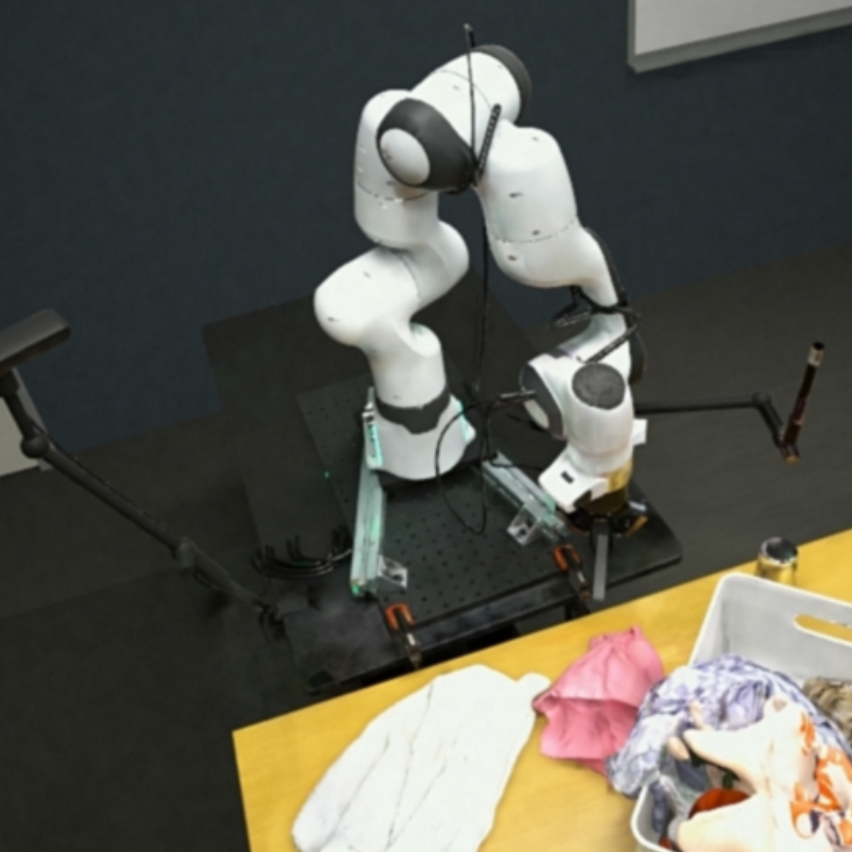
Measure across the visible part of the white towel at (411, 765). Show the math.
Actual size: about 20.5 cm
Edge pixels: (353, 741), (499, 802)
Size in pixels = sqrt((499 - 353)^2 + (802 - 741)^2) = 158 px
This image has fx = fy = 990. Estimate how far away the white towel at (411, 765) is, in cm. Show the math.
Distance = focal length * actual size / size in pixels = 990 * 20.5 / 158 = 128.4 cm
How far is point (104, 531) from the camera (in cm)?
270.8
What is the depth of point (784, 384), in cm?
290.5
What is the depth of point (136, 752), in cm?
217.1
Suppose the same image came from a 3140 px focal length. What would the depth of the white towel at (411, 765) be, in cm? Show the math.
Distance = focal length * actual size / size in pixels = 3140 * 20.5 / 158 = 407.4 cm
